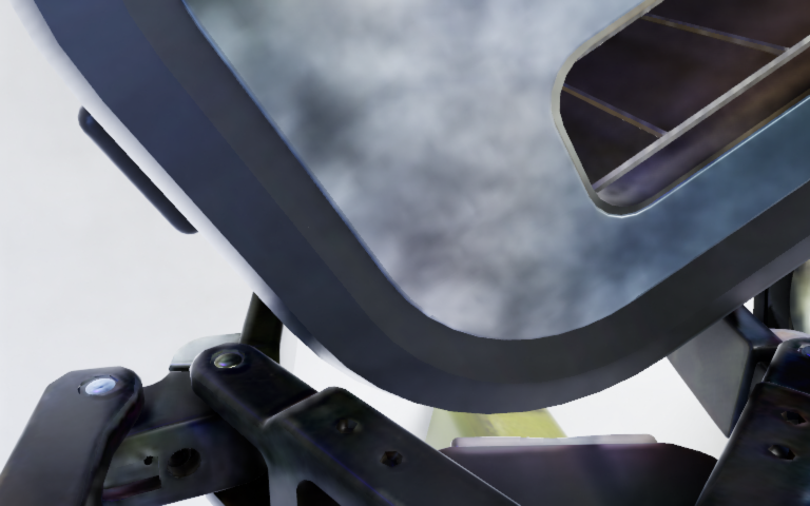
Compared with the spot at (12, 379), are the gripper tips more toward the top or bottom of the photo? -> top
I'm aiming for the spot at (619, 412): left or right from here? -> right
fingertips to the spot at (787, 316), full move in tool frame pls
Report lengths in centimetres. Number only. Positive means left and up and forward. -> -23.3, -13.3, 20.0
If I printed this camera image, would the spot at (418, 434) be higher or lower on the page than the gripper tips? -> lower
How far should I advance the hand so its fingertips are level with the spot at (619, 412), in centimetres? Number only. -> 18.1
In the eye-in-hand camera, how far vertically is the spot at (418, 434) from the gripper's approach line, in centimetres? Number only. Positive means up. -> -17.2
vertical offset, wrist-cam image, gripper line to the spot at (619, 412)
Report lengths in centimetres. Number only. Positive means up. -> -18.6
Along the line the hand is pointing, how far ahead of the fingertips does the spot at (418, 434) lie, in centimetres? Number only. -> 15.1
